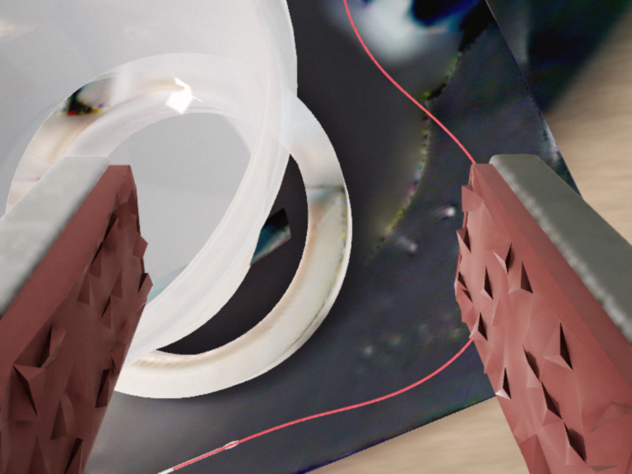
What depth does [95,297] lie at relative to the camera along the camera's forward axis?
56 millimetres

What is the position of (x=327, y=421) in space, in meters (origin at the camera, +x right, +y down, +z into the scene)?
(0.003, 0.056, 0.198)

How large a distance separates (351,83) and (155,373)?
0.108 m

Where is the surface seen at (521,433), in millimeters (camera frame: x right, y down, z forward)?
(17, 16, 54)

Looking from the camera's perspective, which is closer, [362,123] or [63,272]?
[63,272]

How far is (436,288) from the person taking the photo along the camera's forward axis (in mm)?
201

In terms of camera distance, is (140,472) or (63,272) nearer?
(63,272)

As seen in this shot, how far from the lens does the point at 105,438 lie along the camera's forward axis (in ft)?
0.667

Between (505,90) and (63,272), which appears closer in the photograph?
(63,272)

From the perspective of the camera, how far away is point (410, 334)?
19.9 cm

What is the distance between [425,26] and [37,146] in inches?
4.95

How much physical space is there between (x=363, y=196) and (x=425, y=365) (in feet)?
0.182

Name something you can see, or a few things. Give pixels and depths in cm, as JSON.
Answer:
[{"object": "tape roll", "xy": [318, 251], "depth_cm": 18.1}]

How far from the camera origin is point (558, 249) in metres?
0.052

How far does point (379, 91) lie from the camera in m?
0.210

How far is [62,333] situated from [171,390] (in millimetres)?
140

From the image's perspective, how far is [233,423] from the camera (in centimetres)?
20.1

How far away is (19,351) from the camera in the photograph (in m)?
0.041
